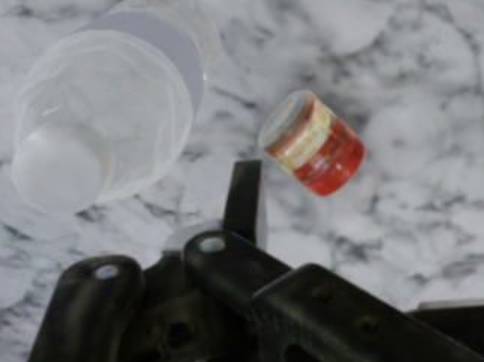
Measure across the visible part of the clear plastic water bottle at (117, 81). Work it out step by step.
Physical size ≈ 5.6 cm
Edge pixels: (55, 43), (191, 128)
Size in the image = √((191 − 55)² + (128 − 43)²) = 160 px
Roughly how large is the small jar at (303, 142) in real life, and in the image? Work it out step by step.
Physical size ≈ 4.5 cm
Edge pixels: (281, 167), (332, 111)
Size in the image = √((332 − 281)² + (167 − 111)²) = 76 px
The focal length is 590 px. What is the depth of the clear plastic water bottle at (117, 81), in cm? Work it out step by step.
Distance from the camera = focal length × physical size / size in the image = 590 × 5.6 / 160 = 20.6 cm
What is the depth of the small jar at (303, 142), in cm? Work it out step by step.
Distance from the camera = focal length × physical size / size in the image = 590 × 4.5 / 76 = 34.9 cm
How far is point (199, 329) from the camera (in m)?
0.11
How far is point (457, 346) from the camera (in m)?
0.08
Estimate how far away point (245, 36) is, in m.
0.36
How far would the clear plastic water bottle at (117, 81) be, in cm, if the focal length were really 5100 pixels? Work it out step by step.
Distance from the camera = focal length × physical size / size in the image = 5100 × 5.6 / 160 = 178.5 cm
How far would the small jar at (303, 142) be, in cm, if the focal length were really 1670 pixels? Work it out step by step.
Distance from the camera = focal length × physical size / size in the image = 1670 × 4.5 / 76 = 98.9 cm
